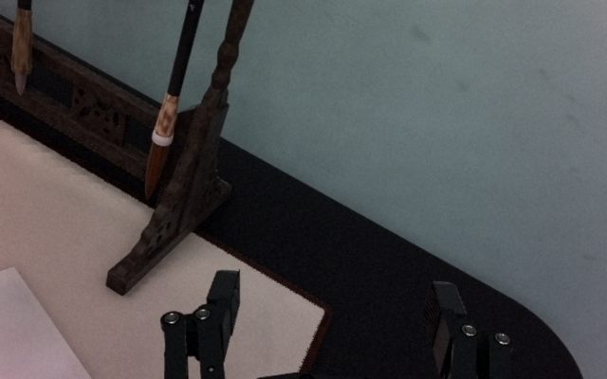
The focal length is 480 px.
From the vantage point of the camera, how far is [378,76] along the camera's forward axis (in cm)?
46.2

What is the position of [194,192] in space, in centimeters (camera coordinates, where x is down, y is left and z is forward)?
(0.2, 8.0, 35.1)

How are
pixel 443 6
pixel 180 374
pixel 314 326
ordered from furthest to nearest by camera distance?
pixel 443 6, pixel 314 326, pixel 180 374

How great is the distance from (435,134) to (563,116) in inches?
4.37

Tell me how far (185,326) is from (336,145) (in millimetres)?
376

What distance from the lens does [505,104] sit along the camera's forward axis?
17.02 inches

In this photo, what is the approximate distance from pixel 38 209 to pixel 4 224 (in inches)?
1.01

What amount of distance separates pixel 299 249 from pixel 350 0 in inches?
9.22

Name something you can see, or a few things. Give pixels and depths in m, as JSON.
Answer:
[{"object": "dark brown wooden brush rack", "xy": [197, 144], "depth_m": 0.314}, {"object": "black hanging brush", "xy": [21, 60], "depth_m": 0.331}]

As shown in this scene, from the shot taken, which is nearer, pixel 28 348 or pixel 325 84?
pixel 28 348

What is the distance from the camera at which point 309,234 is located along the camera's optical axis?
454 millimetres

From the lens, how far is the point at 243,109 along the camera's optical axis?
0.533m

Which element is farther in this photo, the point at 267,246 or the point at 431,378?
the point at 267,246

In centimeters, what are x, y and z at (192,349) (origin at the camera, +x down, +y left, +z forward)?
(5.3, 3.7, 15.8)

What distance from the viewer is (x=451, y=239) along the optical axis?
1.685 feet

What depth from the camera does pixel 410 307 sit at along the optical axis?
0.427 meters

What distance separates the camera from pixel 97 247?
13.75 inches

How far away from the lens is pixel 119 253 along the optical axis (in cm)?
35.3
